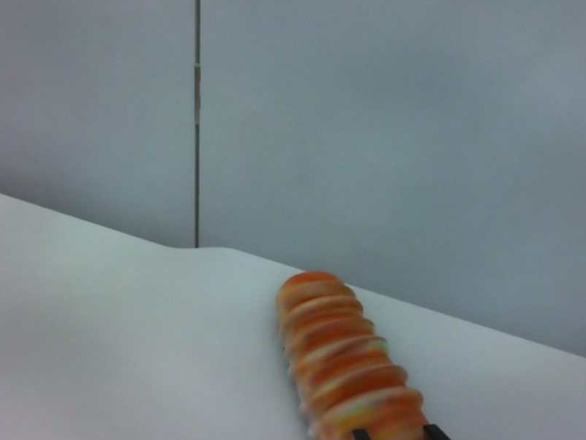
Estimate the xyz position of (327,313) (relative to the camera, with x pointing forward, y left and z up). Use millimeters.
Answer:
(233, -23, -62)

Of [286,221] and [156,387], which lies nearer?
[156,387]

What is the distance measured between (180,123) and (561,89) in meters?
0.259

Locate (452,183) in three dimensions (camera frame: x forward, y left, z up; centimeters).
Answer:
(25.0, -11.3, 2.6)

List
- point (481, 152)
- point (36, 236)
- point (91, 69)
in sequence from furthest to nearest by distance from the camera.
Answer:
point (36, 236) → point (91, 69) → point (481, 152)

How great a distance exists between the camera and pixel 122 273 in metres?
0.287

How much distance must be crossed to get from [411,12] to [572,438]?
289 millimetres

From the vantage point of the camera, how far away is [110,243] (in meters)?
0.314

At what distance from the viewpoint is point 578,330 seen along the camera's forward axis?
0.927 ft

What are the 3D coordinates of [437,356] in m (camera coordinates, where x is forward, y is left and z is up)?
(0.269, -0.110, -0.104)

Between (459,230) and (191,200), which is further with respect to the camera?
(191,200)

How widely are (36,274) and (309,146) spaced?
9.33 inches

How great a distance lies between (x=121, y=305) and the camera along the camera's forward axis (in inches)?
10.26

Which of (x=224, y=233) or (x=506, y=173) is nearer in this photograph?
(x=506, y=173)

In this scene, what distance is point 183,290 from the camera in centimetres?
28.3

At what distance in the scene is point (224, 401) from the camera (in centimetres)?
21.5

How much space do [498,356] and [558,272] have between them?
0.258 feet

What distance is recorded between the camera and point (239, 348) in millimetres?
247

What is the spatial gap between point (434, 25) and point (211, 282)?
243mm

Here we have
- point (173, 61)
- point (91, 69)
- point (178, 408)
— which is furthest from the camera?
point (91, 69)

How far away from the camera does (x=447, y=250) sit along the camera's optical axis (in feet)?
0.909

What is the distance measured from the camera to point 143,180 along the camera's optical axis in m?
0.323

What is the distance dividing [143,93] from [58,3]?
84 millimetres
